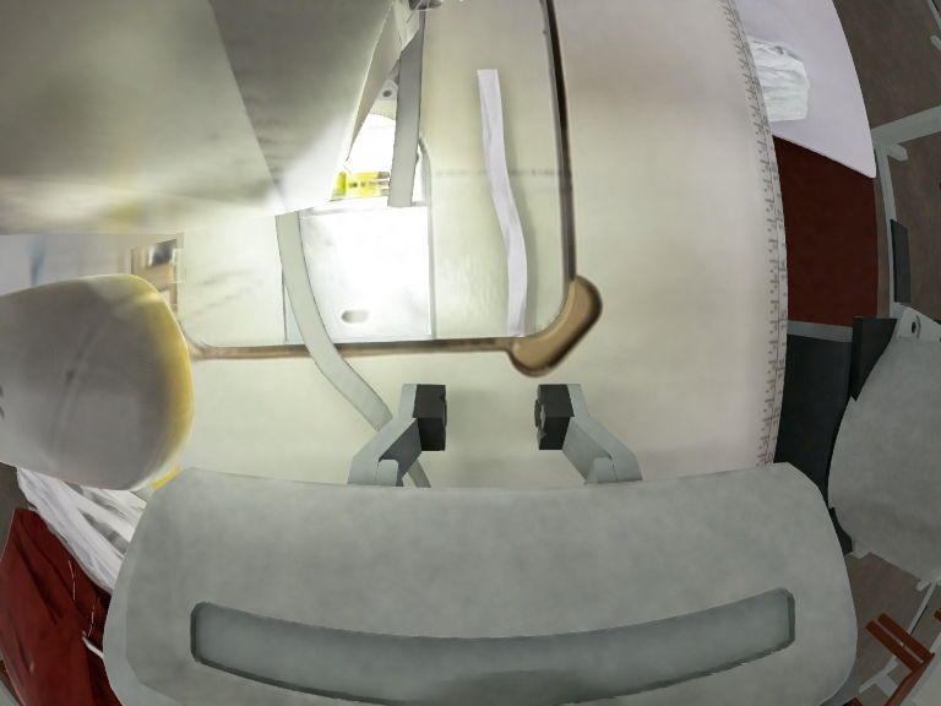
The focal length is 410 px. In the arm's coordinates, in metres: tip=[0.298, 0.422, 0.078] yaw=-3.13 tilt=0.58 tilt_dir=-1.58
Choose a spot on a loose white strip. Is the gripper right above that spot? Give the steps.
Loose white strip: pixel (496, 145)
Where the gripper would land: (487, 380)
Error right in the image ≈ 0.003 m
Error up in the image ≈ 0.097 m
Image right, in the arm's axes = (cos(yaw), sin(yaw)) = (cos(-3.13), sin(-3.13)) = (-1.000, -0.012)
Image up, in the arm's axes = (-sin(yaw), cos(yaw)) = (0.012, -1.000)
Move = error right × image right + error up × image up = 0.003 × (-1.000, -0.012) + 0.097 × (0.012, -1.000) = (-0.002, -0.097) m
Goal = tip + move = (0.298, 0.422) + (-0.002, -0.097) = (0.296, 0.325) m
Length of the move = √((-0.002)² + (-0.097)²) = 0.097 m
Lined up (within 0.02 m)? 0.097 ≥ 0.02, so no
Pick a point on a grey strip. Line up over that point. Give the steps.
Grey strip: pixel (288, 226)
Where the gripper would land: (487, 380)
Error right in the image ≈ -0.084 m
Error up in the image ≈ 0.067 m
Image right, in the arm's axes = (cos(yaw), sin(yaw)) = (cos(-3.13), sin(-3.13)) = (-1.000, -0.012)
Image up, in the arm's axes = (-sin(yaw), cos(yaw)) = (0.012, -1.000)
Move = error right × image right + error up × image up = -0.084 × (-1.000, -0.012) + 0.067 × (0.012, -1.000) = (0.085, -0.066) m
Goal = tip + move = (0.298, 0.422) + (0.085, -0.066) = (0.383, 0.356) m
Length of the move = √(0.085² + (-0.066)²) = 0.108 m
Lined up to begin with (within 0.02 m)? 0.108 ≥ 0.02, so no
